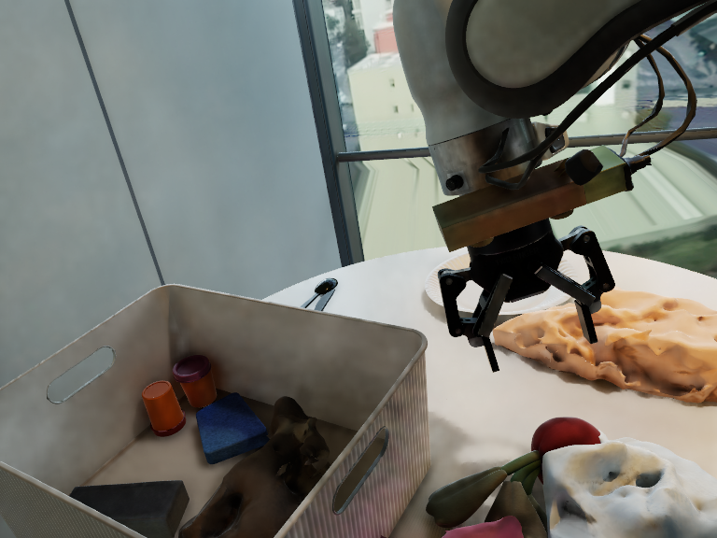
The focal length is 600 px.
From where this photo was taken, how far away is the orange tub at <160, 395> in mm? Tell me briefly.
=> Roughly 720 millimeters from the viewpoint.
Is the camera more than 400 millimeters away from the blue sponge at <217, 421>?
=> yes
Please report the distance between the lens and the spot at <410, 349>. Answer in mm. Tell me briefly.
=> Roughly 595 millimeters.
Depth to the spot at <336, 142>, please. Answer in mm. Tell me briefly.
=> About 2249 millimeters.
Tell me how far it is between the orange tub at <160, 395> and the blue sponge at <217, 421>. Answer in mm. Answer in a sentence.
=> My estimate is 77 millimeters.
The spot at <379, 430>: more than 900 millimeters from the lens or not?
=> no
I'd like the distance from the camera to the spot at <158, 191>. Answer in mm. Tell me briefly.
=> Maybe 1233 millimeters.
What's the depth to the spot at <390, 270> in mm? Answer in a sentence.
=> Its depth is about 1050 millimeters.
